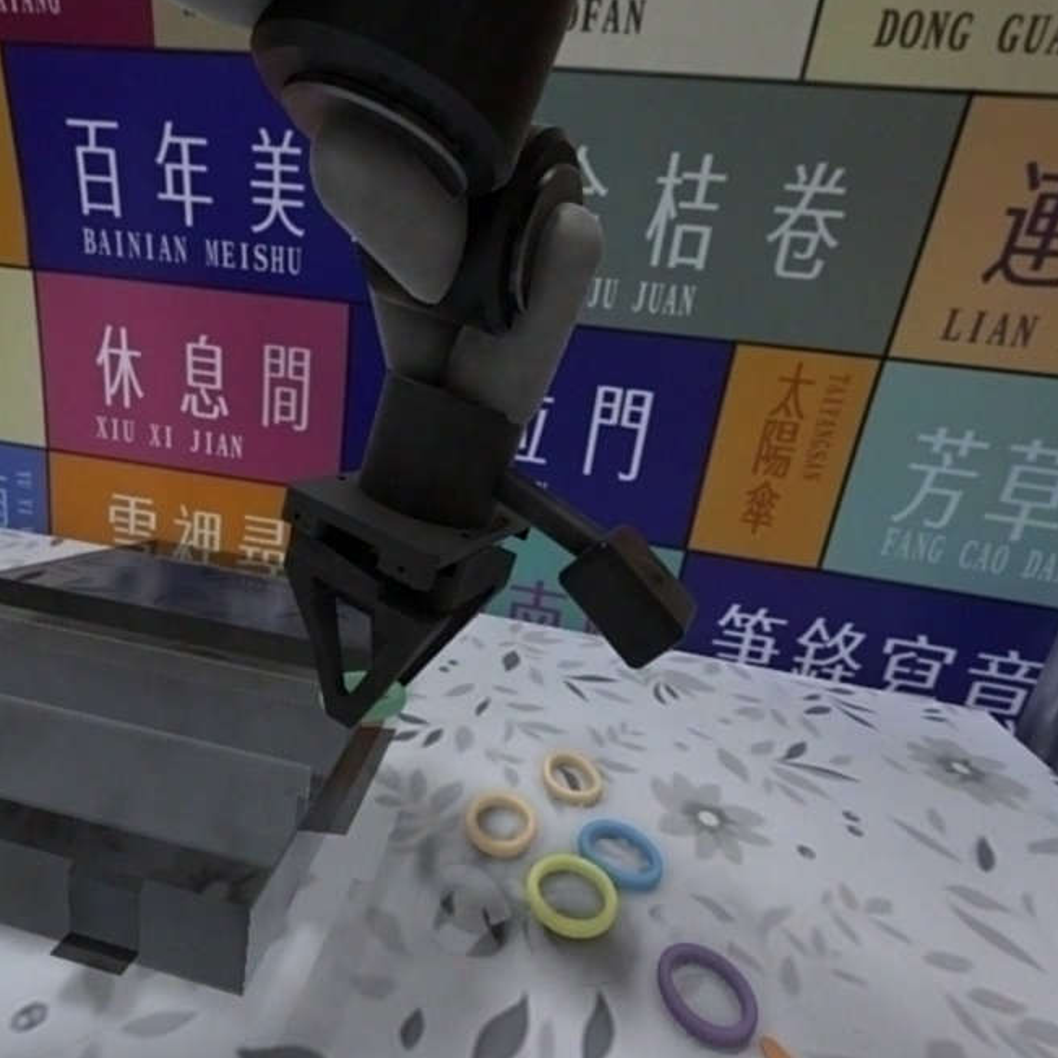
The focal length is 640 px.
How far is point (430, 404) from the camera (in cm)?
22.0
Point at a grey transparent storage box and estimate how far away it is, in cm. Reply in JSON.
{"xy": [210, 909], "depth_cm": 22.2}
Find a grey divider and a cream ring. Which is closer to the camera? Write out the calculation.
Grey divider: pixel (67, 750), depth ≈ 29.4 cm
Cream ring: pixel (570, 760), depth ≈ 39.1 cm
Compare the depths: 29.4 < 39.1
Closer: grey divider
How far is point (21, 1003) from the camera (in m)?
0.23
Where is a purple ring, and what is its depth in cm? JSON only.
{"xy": [687, 1016], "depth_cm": 24.2}
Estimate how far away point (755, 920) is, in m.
0.30
